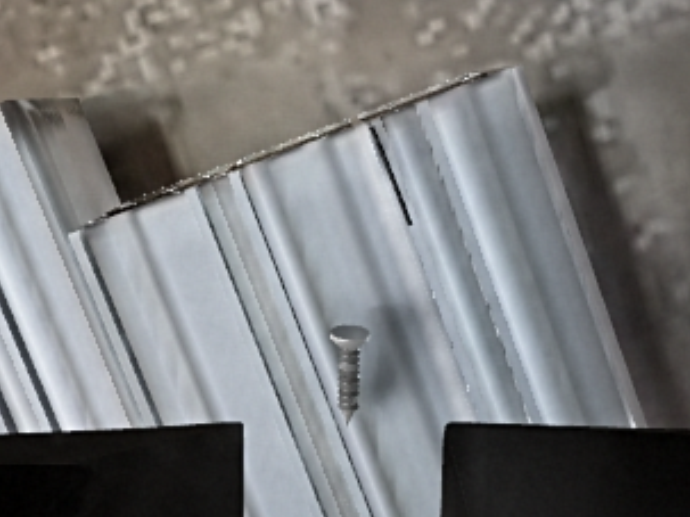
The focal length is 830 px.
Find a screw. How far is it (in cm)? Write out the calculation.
Position in the image: (349, 358)
Endpoints: (349, 326), (349, 421)
Size in the image = 421 - 326 = 95 px
True size ≈ 1.9 cm
Depth = focal length × true size / size in the image = 830 × 1.9 / 95 = 16.6 cm
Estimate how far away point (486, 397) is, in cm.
16.1
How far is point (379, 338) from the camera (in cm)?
16.2
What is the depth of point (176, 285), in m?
0.164
